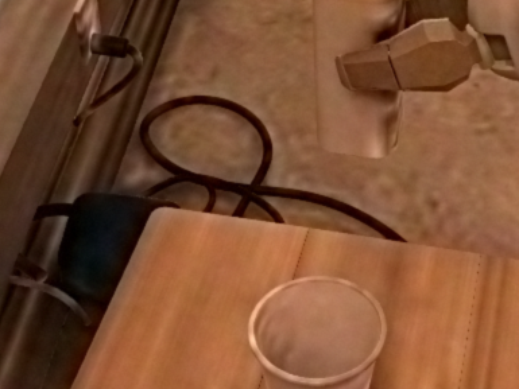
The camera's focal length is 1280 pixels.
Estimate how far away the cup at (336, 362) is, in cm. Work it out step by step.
Physical size ≈ 9.0 cm
Endpoints: (267, 386), (384, 346)
Apparent size = √((384 − 267)² + (386 − 346)²) = 124 px
Depth = focal length × physical size / apparent size = 1280 × 9.0 / 124 = 92.9 cm
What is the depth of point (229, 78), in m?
2.021
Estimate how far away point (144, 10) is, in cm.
214.4
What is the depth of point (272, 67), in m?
2.049
